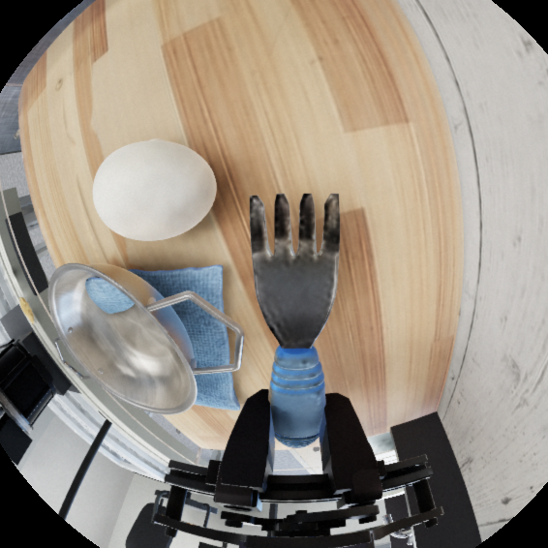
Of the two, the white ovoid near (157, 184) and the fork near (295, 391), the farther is the fork.
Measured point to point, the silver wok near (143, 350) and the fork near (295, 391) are 10.5 centimeters apart.
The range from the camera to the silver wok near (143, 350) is 12.8 centimeters.
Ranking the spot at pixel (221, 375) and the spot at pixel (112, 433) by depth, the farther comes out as the spot at pixel (112, 433).
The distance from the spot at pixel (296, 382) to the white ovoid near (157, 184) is 7.8 centimeters.
